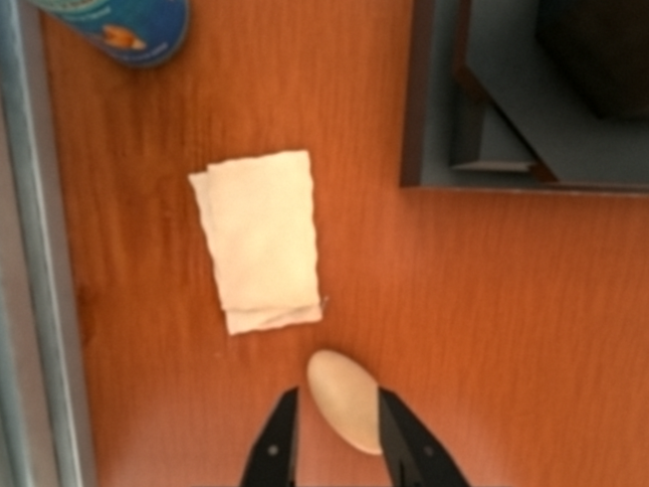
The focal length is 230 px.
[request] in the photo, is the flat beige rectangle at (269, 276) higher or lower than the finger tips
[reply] higher
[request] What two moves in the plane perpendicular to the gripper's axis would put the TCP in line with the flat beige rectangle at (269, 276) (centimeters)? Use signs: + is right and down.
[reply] (-4.3, -5.9)
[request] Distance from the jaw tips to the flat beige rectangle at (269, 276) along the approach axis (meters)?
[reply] 0.044
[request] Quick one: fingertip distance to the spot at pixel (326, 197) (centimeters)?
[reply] 11.8
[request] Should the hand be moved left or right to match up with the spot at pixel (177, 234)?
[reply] left
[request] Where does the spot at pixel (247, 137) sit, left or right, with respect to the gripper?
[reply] left
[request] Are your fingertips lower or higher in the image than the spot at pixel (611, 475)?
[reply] higher
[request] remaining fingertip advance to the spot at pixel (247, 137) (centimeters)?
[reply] 2.8
